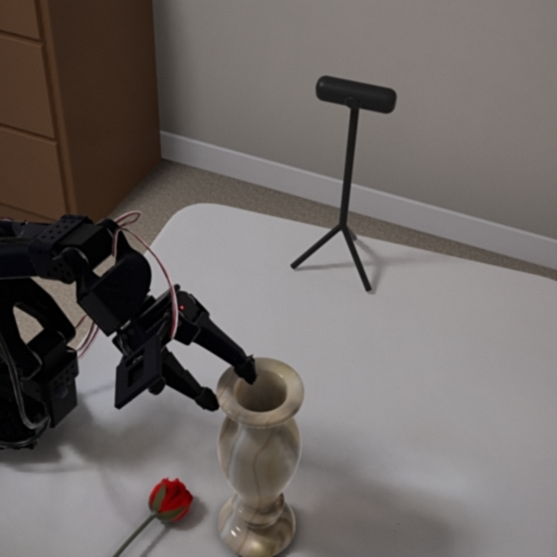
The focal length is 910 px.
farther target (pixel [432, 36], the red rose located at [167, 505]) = pixel [432, 36]
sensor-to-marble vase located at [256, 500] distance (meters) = 0.81
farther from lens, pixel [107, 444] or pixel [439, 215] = pixel [439, 215]
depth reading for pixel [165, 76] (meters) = 2.53
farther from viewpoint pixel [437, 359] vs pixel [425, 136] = pixel [425, 136]
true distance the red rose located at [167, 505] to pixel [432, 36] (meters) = 1.57
